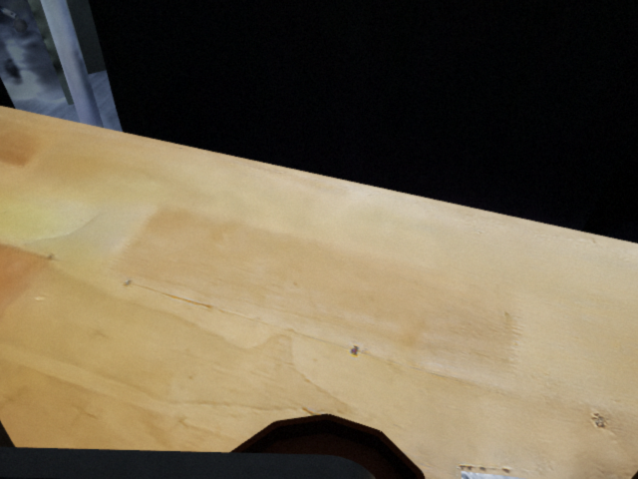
Prompt: Is the point at [140, 306] more than 20 centimeters from where the picture was taken?
Options: Yes | No
Response: Yes

Prompt: Of the point at [526, 175] and the point at [152, 318], which one is farther from the camera?
Options: the point at [152, 318] | the point at [526, 175]
Response: the point at [526, 175]

Prompt: Tell me the distance from the camera to the point at [371, 285].
Options: 24 centimeters | 15 centimeters | 36 centimeters | 55 centimeters
Response: 36 centimeters

Prompt: Which one is more in the foreground, the point at [8, 160] or the point at [269, 396]?
Options: the point at [269, 396] | the point at [8, 160]
Response: the point at [269, 396]

